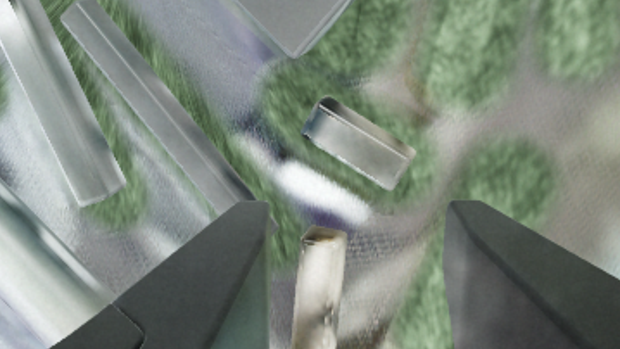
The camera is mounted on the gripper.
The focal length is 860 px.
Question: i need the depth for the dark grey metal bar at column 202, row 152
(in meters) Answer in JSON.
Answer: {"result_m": 0.189}

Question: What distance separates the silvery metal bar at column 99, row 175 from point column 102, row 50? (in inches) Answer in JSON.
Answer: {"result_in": 1.1}

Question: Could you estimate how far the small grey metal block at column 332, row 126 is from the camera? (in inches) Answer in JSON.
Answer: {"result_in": 7.0}

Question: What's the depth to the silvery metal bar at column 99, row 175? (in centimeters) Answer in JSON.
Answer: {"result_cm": 19.7}

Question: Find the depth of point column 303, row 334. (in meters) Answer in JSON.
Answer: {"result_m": 0.194}

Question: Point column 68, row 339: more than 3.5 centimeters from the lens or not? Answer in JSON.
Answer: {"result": true}

